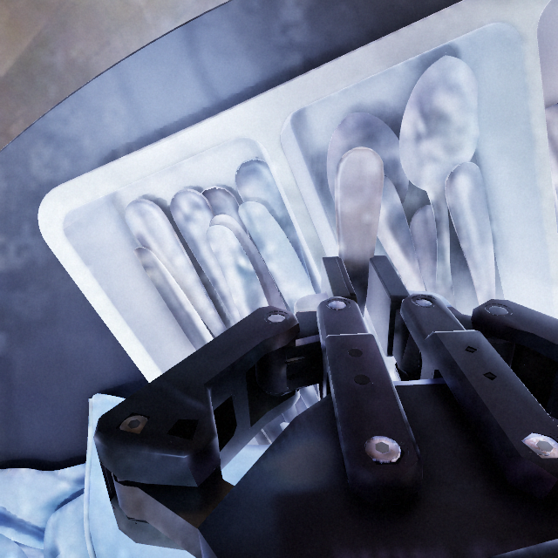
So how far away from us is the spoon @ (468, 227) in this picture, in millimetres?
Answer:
213 mm
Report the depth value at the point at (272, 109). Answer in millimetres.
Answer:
156 mm
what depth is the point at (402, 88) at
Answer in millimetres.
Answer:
194 mm
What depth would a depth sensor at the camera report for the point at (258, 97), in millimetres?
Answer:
154 mm
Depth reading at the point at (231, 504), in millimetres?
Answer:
72 mm
